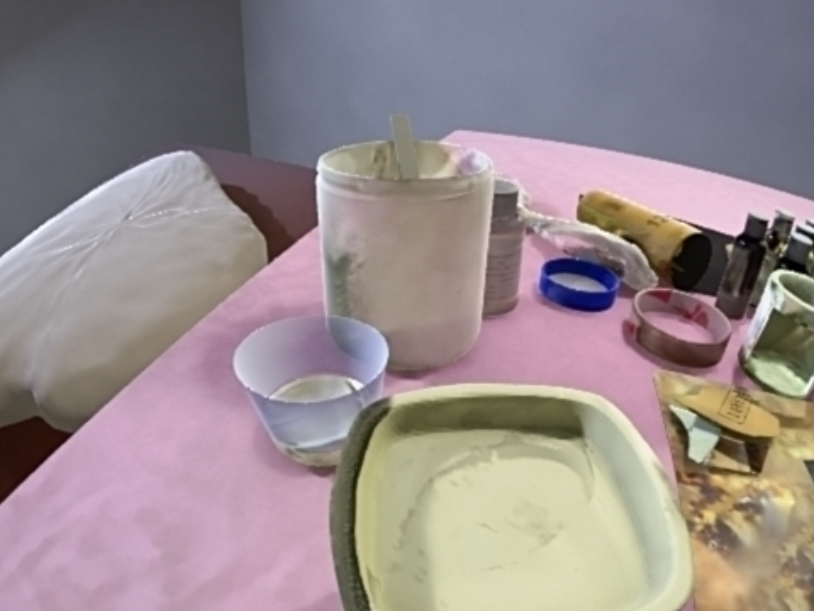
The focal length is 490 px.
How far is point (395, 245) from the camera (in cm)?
26.8
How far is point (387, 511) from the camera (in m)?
0.124
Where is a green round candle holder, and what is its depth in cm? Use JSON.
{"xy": [804, 309], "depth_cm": 24.7}
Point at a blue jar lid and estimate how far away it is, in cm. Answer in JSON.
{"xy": [594, 294], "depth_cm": 36.7}
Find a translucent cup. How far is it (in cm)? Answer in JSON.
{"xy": [304, 435], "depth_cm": 22.9}
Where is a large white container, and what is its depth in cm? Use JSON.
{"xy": [424, 229], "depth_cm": 26.3}
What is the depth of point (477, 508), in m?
0.124
